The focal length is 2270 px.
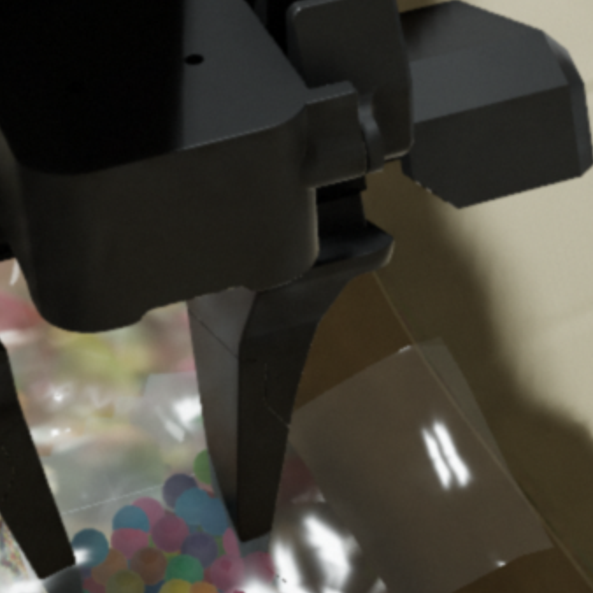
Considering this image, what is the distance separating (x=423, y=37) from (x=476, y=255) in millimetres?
141

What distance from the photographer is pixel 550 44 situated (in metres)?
0.43

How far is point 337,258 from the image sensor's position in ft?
1.38

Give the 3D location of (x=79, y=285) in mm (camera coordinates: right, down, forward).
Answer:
(-34, -2, 355)

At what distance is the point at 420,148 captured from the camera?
41.7 cm

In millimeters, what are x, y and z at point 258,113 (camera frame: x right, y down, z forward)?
(-6, -29, 353)

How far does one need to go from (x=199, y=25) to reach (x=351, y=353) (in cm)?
23.9

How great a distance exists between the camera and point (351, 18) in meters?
0.36

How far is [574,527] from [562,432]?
0.03 m

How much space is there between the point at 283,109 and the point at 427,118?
6.9 cm

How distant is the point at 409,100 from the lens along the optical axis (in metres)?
0.37

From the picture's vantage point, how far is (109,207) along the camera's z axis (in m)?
0.35

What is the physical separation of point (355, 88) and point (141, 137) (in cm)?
3.5

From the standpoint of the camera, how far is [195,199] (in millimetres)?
352

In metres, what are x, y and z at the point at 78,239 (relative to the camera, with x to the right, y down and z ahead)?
(-0.034, -0.009, 0.349)

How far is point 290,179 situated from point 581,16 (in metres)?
0.29

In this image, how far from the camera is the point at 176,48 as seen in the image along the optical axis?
0.37 m

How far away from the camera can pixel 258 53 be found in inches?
14.43
